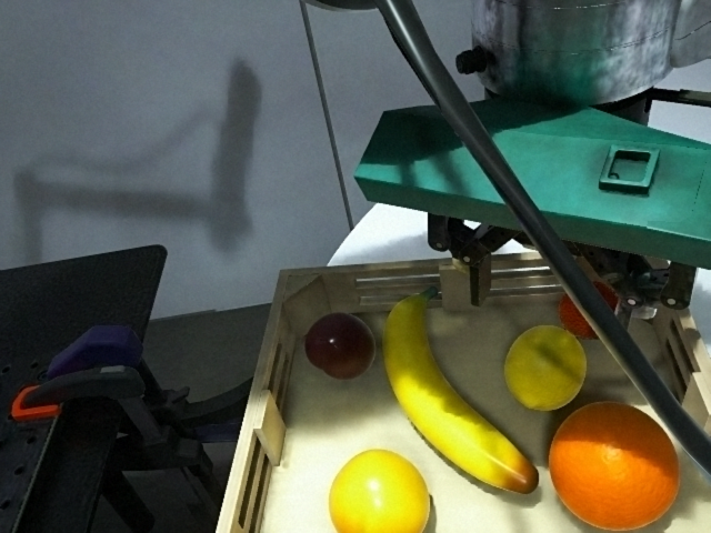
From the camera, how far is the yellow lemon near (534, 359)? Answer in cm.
40 centimetres
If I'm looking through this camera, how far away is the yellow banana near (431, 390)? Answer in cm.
41 centimetres
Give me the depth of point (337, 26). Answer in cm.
116 centimetres
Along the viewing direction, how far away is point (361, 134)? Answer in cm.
132 centimetres
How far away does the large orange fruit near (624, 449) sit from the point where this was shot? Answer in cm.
33 centimetres
